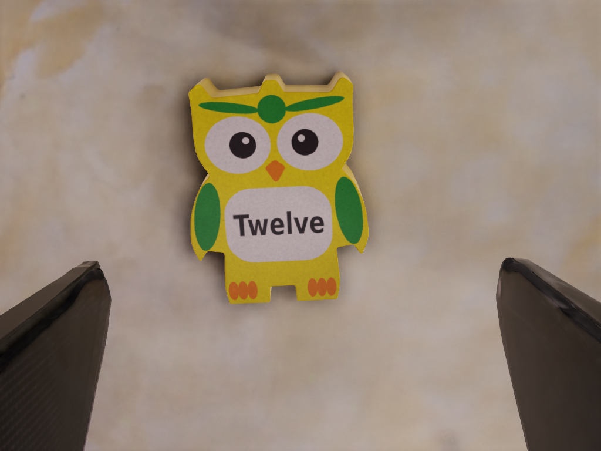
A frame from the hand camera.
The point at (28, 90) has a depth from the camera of 8.6 inches.
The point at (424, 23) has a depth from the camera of 8.4 inches.
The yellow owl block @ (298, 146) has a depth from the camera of 8.1 inches.
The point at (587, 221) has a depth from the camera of 9.2 inches.
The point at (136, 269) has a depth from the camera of 9.4 inches.
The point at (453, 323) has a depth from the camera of 9.6 inches.
